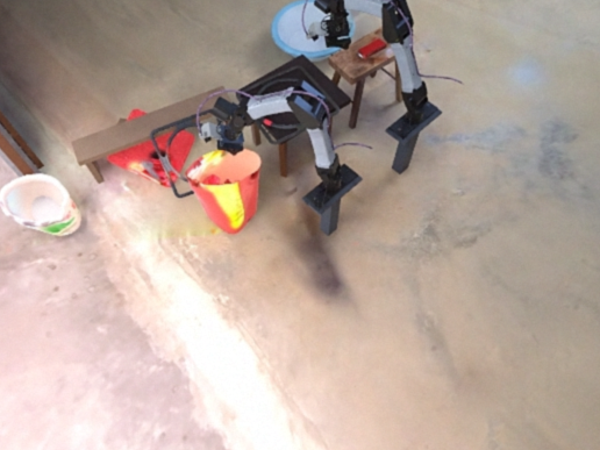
How far away does the white container @ 31,209 sit from the point where this was shot?
Answer:
About 7.0 ft.
From the camera, how far is the wooden stool @ 345,65?
Answer:
About 7.0 ft.
Quick check: how far is the wooden stool @ 345,65 from the white container @ 31,209?
Answer:
About 5.2 ft.
Is the gap between the camera and the point at 585,212 smaller than 4.4 ft? Answer yes or no.
Answer:
No.
For the point at 541,72 and the point at 385,58, which is farther from the camera?
Answer:
The point at 541,72.
Does the point at 420,171 lie farther from the camera than the point at 51,28? Answer yes or no.
Answer:
No.
Under 3.8 ft from the camera, the point at 144,372? Answer yes or no.
Answer:
No.
